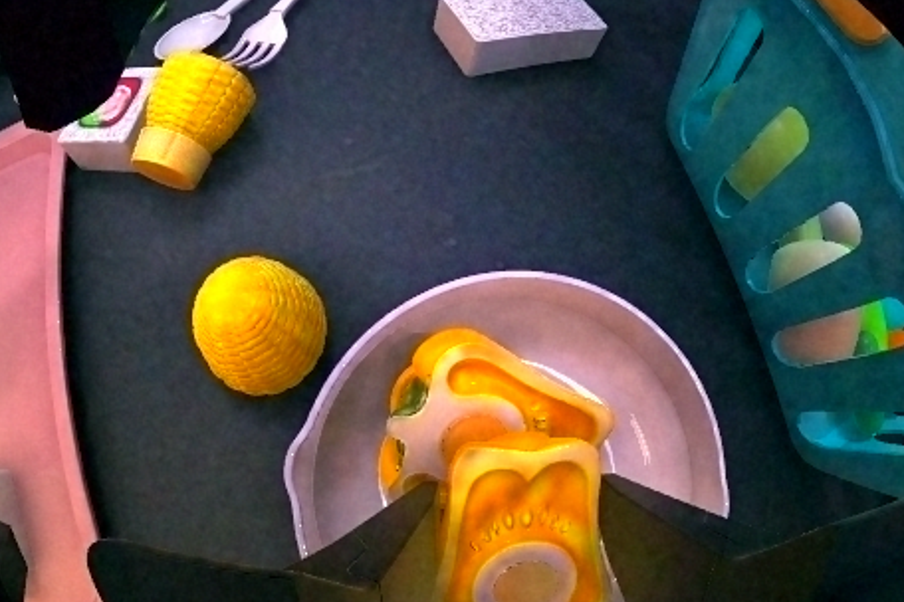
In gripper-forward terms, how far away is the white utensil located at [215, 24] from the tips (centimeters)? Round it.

roughly 7 centimeters

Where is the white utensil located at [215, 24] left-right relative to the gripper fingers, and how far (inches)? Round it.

5 inches to the left

